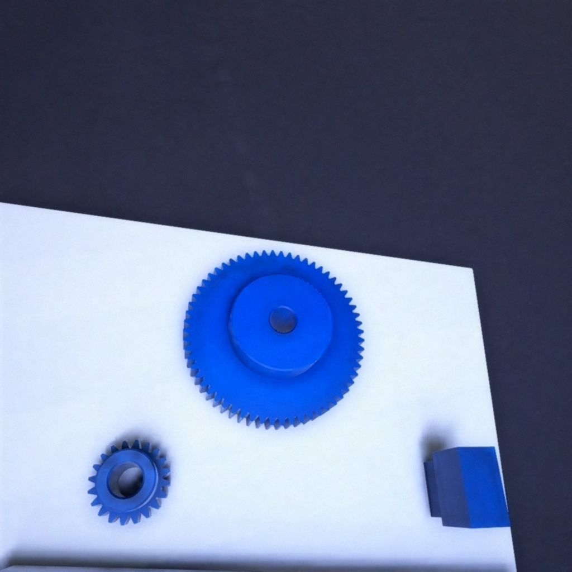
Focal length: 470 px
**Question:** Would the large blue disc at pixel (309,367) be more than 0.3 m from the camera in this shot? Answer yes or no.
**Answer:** No.

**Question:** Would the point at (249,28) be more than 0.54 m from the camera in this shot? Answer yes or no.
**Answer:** No.

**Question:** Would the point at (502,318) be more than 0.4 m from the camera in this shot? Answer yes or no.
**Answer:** No.

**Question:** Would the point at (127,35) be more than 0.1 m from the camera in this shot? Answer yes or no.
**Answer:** Yes.

